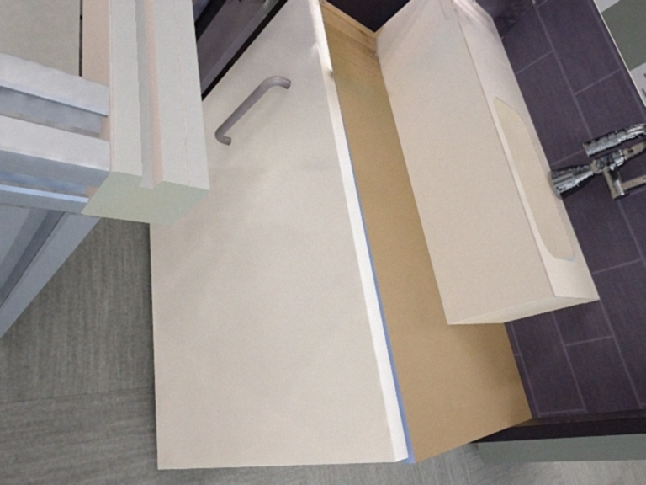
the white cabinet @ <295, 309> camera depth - 0.41 m
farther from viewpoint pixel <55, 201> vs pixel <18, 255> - pixel <18, 255>
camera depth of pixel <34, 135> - 0.15 m
